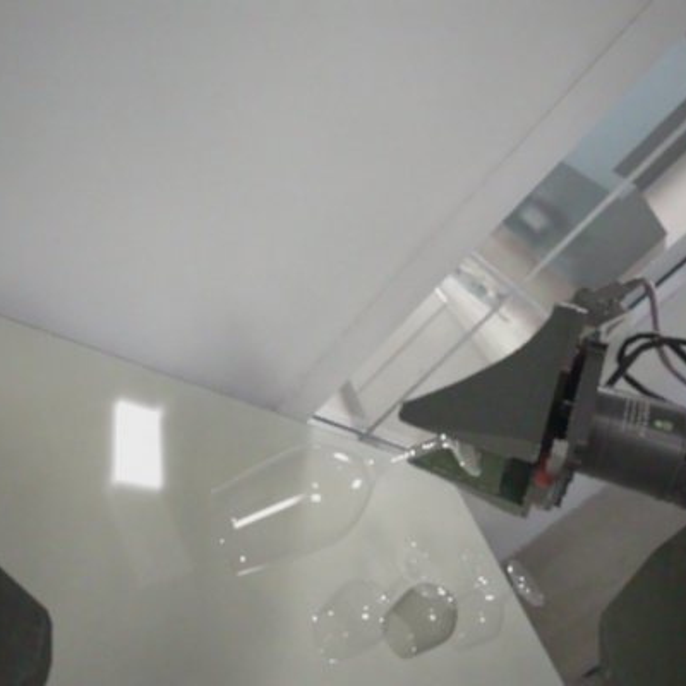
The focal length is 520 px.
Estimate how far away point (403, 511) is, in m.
0.747
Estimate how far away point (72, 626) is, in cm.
35.0
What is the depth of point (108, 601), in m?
0.378
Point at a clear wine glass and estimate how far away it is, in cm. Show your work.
Pixel: (362, 614)
Edges: (318, 648), (430, 558)
Span in pixels = √((430 - 318)² + (648 - 558)²) = 144 px
Actual span ≈ 13.1 cm
Distance from the camera = focal length × actual span / span in pixels = 520 × 13.1 / 144 = 47.3 cm
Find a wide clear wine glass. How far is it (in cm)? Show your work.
Pixel: (264, 525)
Edges: (323, 444), (360, 520)
Span in pixels = √((360 - 323)² + (520 - 444)²) = 85 px
Actual span ≈ 4.9 cm
Distance from the camera = focal length × actual span / span in pixels = 520 × 4.9 / 85 = 30.0 cm
